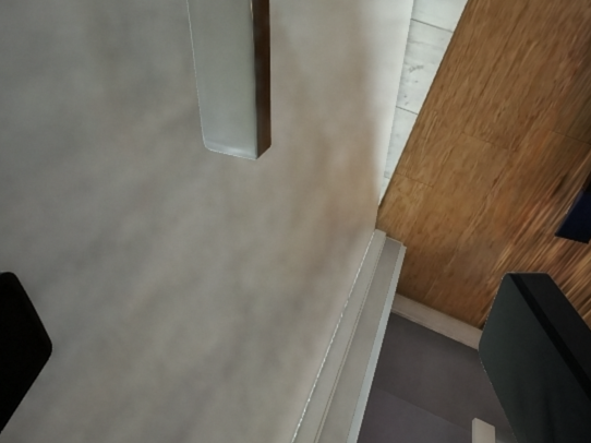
Question: Tell me the distance between the camera and point x=453, y=439.
A: 98.1cm B: 26.6cm C: 41.1cm D: 63.5cm
Answer: A

Question: What's the distance from my viewpoint to point x=427, y=159?
A: 107.7cm B: 192.8cm C: 345.1cm
Answer: A

Question: closer to camera: point x=360, y=397 or point x=435, y=432?
A: point x=435, y=432 B: point x=360, y=397
Answer: B

